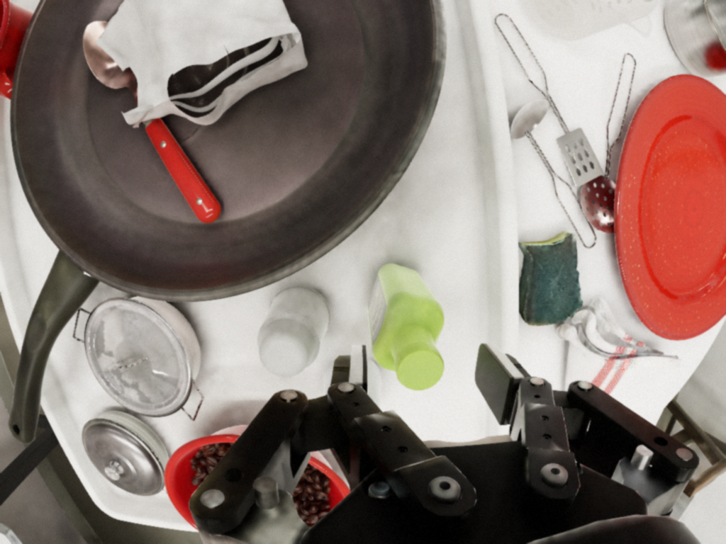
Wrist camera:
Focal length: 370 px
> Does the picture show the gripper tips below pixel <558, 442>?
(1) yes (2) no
2
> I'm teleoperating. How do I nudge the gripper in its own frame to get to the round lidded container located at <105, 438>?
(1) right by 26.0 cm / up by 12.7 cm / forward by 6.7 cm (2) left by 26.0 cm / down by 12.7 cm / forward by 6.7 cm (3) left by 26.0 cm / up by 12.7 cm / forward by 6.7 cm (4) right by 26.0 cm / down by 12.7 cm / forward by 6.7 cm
2
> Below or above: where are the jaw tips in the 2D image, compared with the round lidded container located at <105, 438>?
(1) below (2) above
2
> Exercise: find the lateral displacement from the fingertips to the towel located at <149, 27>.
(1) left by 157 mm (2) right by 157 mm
1
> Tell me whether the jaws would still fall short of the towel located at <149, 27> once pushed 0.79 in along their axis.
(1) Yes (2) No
1
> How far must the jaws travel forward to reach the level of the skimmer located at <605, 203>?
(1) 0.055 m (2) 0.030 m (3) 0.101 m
3
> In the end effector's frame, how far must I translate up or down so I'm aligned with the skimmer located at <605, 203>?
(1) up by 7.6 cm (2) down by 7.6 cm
1
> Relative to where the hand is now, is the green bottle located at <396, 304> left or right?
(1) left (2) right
1
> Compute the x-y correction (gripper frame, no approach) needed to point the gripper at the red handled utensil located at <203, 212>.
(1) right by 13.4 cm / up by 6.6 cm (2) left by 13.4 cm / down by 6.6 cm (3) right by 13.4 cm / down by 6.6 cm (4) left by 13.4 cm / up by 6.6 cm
4
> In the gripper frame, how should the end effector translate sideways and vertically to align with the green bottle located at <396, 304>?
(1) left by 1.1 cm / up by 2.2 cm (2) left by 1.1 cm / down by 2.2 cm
1
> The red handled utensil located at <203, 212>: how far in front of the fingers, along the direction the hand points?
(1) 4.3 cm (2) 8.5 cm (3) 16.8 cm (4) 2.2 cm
2
